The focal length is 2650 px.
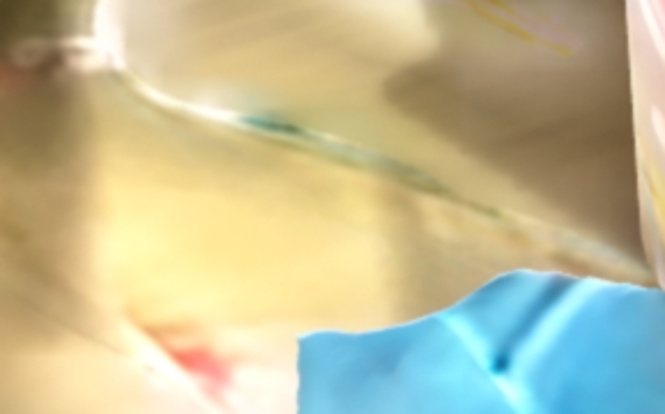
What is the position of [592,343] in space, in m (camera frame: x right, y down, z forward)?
(0.046, 0.024, 0.465)

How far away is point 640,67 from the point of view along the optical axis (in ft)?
1.579

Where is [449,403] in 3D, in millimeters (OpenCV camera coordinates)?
(20, 34, 461)

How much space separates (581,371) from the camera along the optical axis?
1.516 ft

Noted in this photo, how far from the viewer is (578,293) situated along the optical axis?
18.79 inches

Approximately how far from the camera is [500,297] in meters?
0.481

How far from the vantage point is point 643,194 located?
51.8 centimetres

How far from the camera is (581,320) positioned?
470 mm

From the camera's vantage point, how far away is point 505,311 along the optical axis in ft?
1.567

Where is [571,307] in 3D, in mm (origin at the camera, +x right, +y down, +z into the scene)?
(43, 18, 474)

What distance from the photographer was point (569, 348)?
46.7cm

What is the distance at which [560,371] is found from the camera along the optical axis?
463mm
